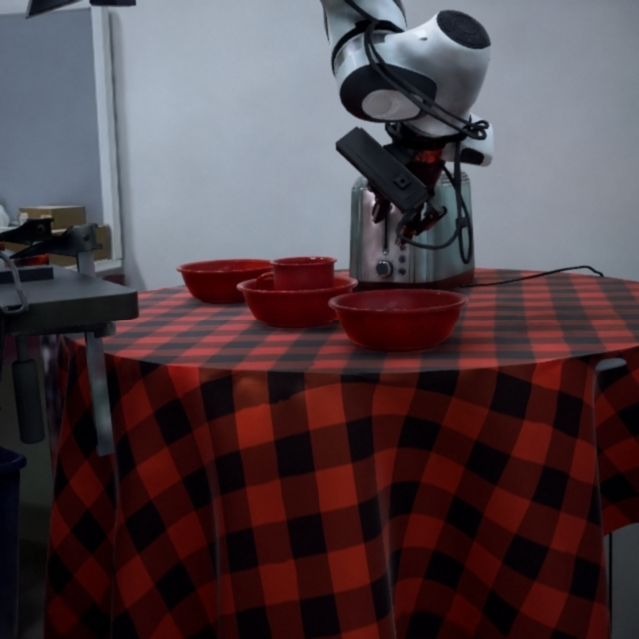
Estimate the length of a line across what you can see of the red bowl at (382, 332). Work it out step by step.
Actual span ≈ 13.6 cm
Edges: (339, 320), (458, 320)
Span in the image = 458 - 339 = 119 px
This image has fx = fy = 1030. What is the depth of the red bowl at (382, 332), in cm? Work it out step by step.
Depth = focal length * actual span / span in the image = 1030 * 13.6 / 119 = 117.7 cm
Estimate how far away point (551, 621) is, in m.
1.110
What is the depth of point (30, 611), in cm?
225.4
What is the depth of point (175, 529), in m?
1.185
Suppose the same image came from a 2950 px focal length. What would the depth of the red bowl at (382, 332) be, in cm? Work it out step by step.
Depth = focal length * actual span / span in the image = 2950 * 13.6 / 119 = 337.1 cm
